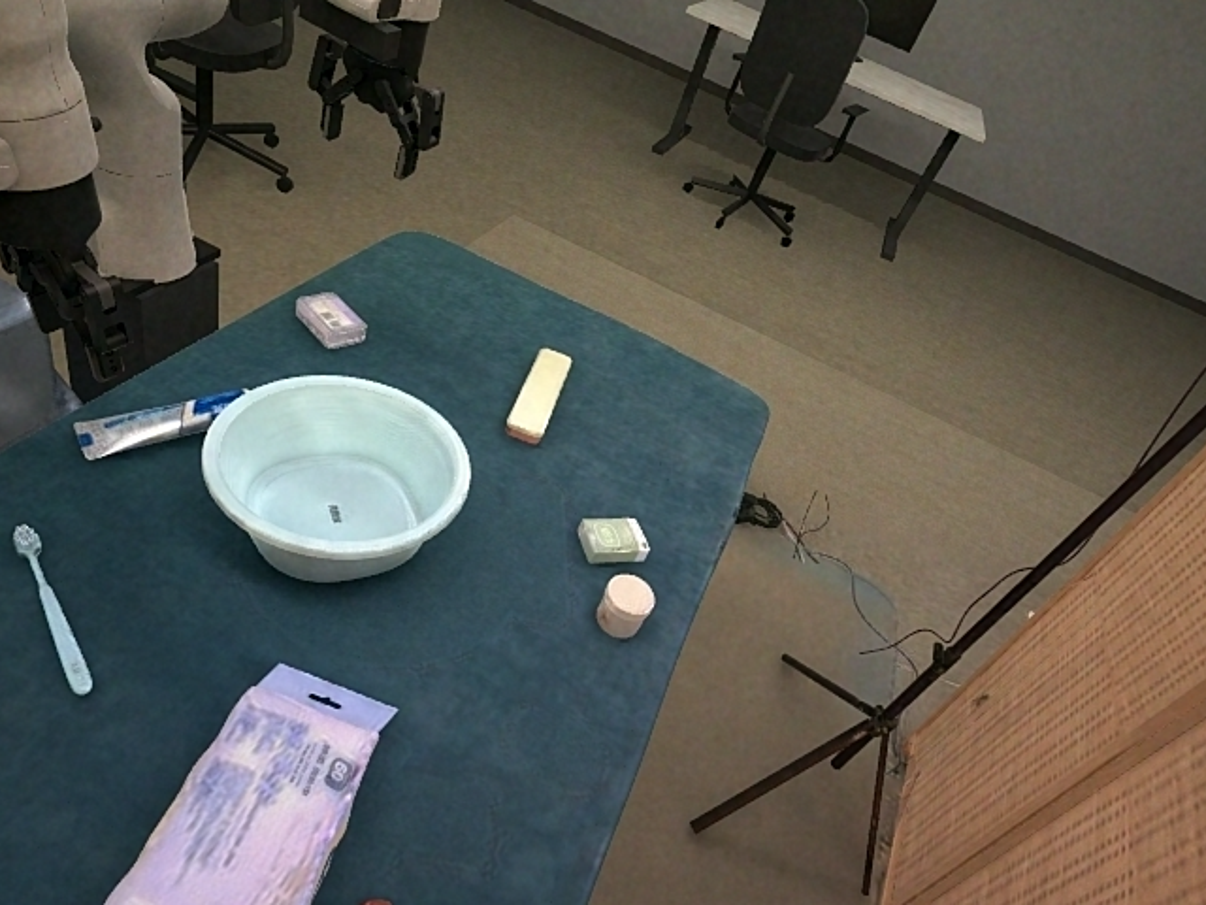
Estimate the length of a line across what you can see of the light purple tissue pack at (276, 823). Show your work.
Real size ≈ 11.7 cm
Opposite edges: (192, 768), (331, 859)
Size in the image = √((331 - 192)² + (859 - 768)²) = 166 px
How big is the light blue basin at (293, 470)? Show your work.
Real size ≈ 23.9 cm
Opposite edges: (264, 385), (412, 554)
Size in the image = √((412 - 264)² + (554 - 385)²) = 225 px
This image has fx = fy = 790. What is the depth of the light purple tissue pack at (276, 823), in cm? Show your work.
Depth = focal length × real size / size in the image = 790 × 11.7 / 166 = 55.7 cm
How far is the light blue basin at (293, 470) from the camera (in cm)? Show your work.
Depth = focal length × real size / size in the image = 790 × 23.9 / 225 = 83.9 cm
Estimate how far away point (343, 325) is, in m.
1.064
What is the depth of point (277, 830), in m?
0.545
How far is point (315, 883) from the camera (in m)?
0.535
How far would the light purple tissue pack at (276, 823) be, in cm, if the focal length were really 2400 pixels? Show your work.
Depth = focal length × real size / size in the image = 2400 × 11.7 / 166 = 169.2 cm
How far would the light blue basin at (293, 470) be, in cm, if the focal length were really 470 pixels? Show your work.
Depth = focal length × real size / size in the image = 470 × 23.9 / 225 = 49.9 cm
